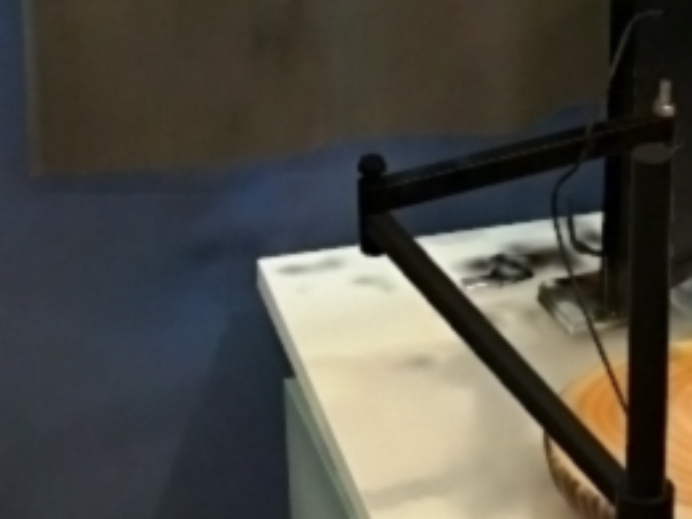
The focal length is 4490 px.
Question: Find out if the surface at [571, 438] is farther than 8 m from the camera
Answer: nope

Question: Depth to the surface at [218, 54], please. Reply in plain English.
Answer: Approximately 4.14 m.

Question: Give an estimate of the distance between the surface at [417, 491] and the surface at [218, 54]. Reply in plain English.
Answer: Straight line: 0.47 m.

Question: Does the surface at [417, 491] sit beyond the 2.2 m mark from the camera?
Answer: yep

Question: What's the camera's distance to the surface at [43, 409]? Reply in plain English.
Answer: It's 4.37 m away.

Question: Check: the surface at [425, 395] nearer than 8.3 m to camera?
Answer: yep

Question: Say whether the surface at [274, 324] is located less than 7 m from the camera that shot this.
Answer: yep

